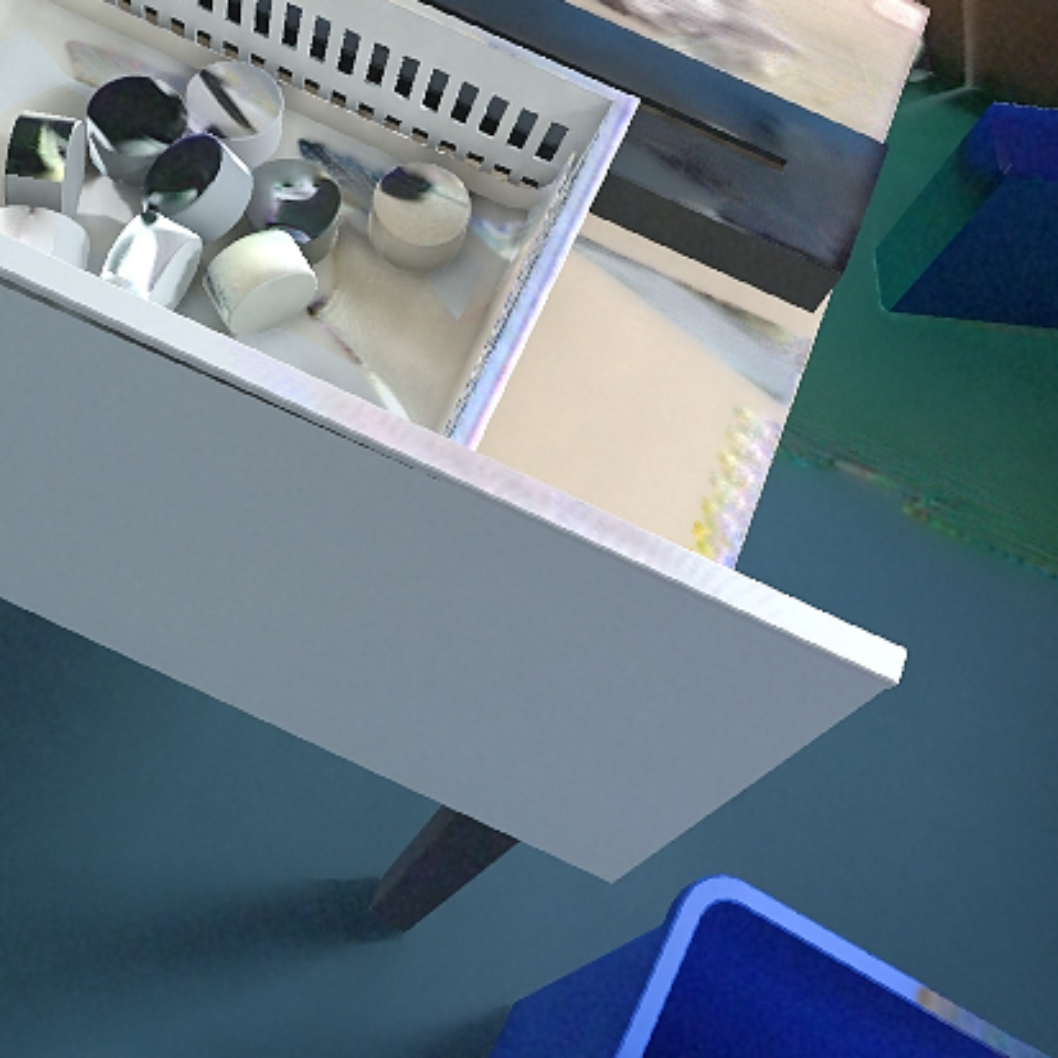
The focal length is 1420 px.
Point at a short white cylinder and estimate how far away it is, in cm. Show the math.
Pixel: (293, 208)
Opposite edges: (253, 179), (338, 231)
Size in pixels = √((338 − 253)² + (231 − 179)²) = 100 px
Actual size ≈ 5.3 cm
Distance = focal length × actual size ÷ size in pixels = 1420 × 5.3 ÷ 100 = 75.3 cm
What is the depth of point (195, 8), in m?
0.79
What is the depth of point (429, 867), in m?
1.00
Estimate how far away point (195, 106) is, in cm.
77.7
